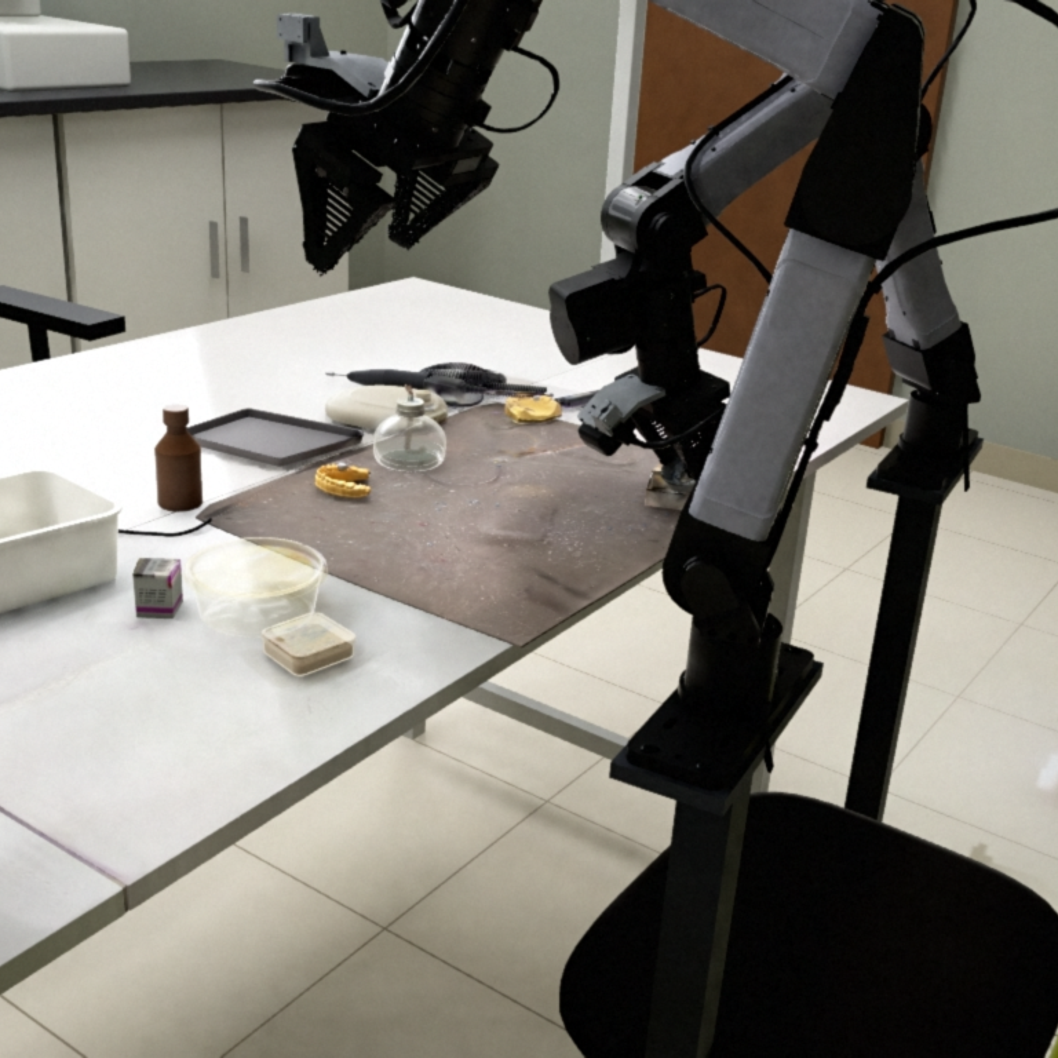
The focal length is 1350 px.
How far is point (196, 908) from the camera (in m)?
1.878
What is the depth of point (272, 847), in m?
2.013
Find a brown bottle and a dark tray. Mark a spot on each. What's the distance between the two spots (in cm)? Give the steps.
Brown bottle: pixel (185, 469), depth ≈ 120.3 cm
Dark tray: pixel (305, 440), depth ≈ 139.9 cm
Gap across the image ≈ 7.1 cm
Depth gap = 139.9 − 120.3 = 19.6 cm
Distance = √(gap across the image² + depth gap²) = √(7.1² + 19.6²) = 20.8 cm
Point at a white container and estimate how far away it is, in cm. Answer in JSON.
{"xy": [55, 536], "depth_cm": 102.8}
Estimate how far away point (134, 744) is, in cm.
88.0
